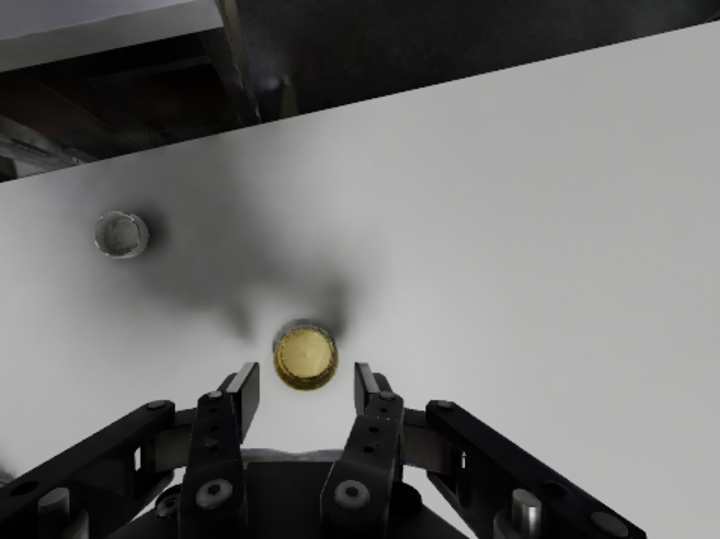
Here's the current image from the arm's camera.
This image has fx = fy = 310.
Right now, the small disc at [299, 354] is 0.041 m from the gripper tips.
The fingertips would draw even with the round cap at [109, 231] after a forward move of 0.039 m.
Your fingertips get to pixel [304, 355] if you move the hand 0.003 m to the left, 0.000 m up and 0.041 m forward.
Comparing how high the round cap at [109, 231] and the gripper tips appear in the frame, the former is higher.
